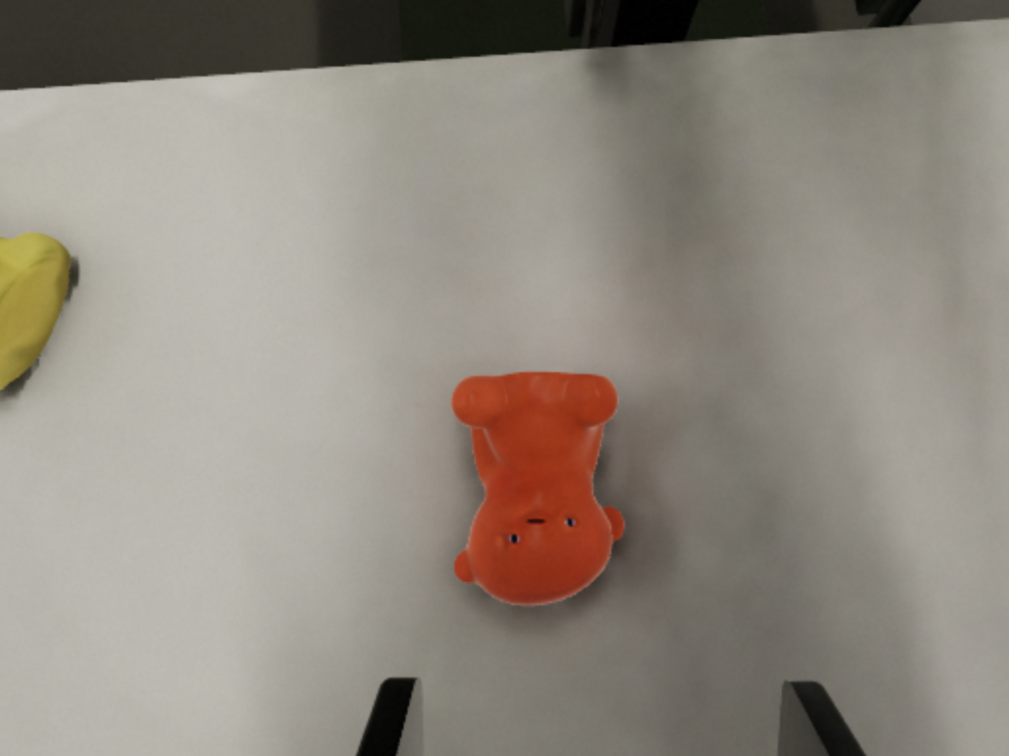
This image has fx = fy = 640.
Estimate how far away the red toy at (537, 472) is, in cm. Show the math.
Actual span ≈ 7.9 cm
Opposite edges: (535, 372), (541, 605)
Span in the image = sqrt((541 - 535)^2 + (605 - 372)^2) = 233 px
Distance from the camera = focal length * actual span / span in the image = 640 * 7.9 / 233 = 21.7 cm
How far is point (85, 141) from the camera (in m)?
0.292
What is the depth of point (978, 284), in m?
0.281
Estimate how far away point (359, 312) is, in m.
0.273
